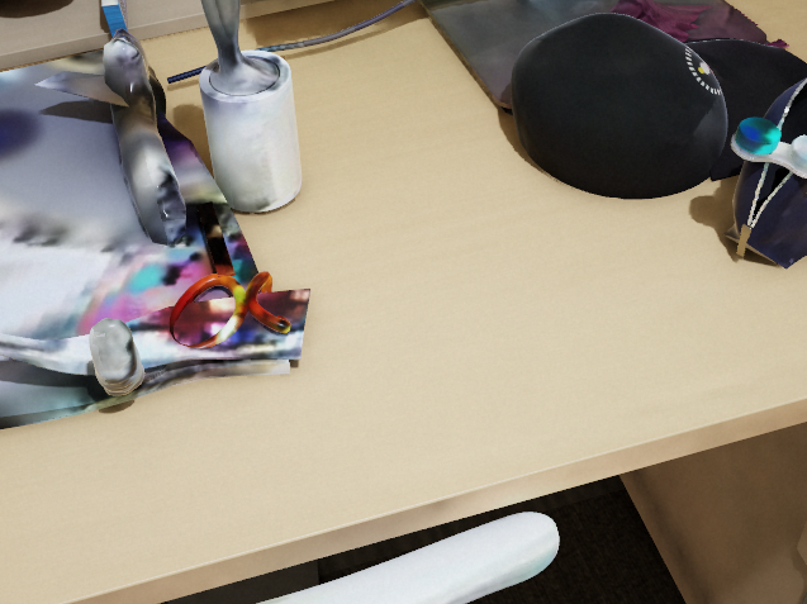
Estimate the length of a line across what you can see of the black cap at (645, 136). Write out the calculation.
True size ≈ 13.5 cm
Edges: (632, 199), (667, 34)
Size in the image = √((667 - 632)² + (199 - 34)²) = 169 px
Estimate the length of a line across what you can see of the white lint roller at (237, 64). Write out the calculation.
True size ≈ 5.9 cm
Edges: (204, 69), (285, 59)
Size in the image = √((285 - 204)² + (69 - 59)²) = 82 px
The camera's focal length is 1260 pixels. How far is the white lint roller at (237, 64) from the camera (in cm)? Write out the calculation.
Depth = focal length × true size / size in the image = 1260 × 5.9 / 82 = 90.7 cm
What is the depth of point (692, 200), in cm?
94.4
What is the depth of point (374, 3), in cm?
116.3
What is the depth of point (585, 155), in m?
0.928
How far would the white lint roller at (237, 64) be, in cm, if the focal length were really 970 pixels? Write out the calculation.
Depth = focal length × true size / size in the image = 970 × 5.9 / 82 = 69.8 cm
